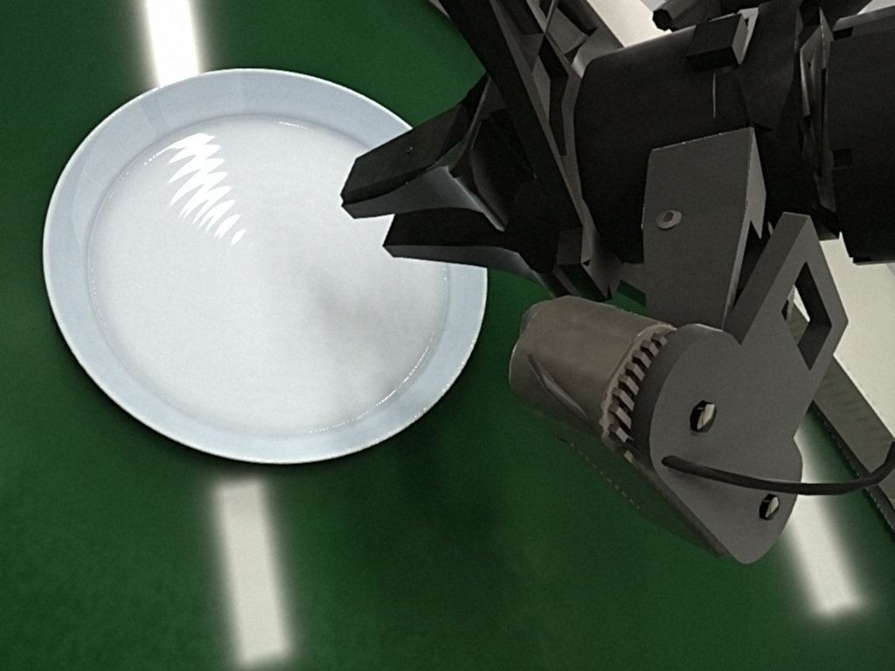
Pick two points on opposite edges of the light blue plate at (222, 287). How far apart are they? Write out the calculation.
Physical span ≈ 17.8 cm
Edge pixels: (159, 86), (354, 451)
Apparent span = √((354 - 159)² + (451 - 86)²) = 414 px
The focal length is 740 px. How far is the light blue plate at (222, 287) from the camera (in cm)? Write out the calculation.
Distance from the camera = focal length · physical span / apparent span = 740 · 17.8 / 414 = 31.8 cm
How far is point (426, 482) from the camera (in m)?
0.315
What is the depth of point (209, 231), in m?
0.319
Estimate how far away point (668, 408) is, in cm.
12.7
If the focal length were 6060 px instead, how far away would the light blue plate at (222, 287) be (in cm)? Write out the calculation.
Distance from the camera = focal length · physical span / apparent span = 6060 · 17.8 / 414 = 260.6 cm
